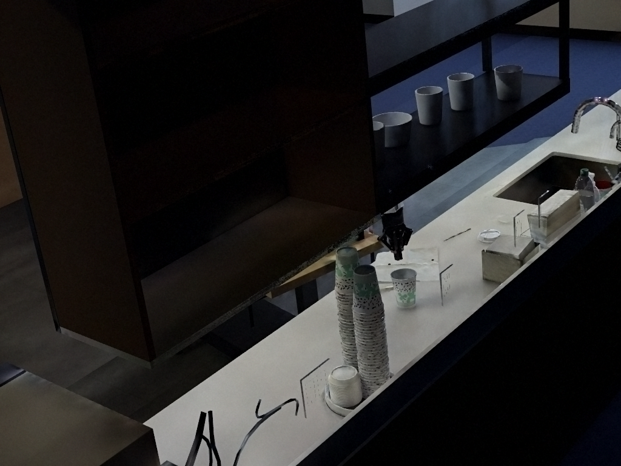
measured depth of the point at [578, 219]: 3.6 m
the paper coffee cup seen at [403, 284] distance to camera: 3.3 m
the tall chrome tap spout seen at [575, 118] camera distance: 4.0 m
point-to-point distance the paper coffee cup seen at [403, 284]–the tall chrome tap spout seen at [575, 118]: 1.2 m
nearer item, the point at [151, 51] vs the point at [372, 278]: the point at [151, 51]
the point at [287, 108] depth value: 2.4 m
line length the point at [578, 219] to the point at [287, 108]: 1.6 m
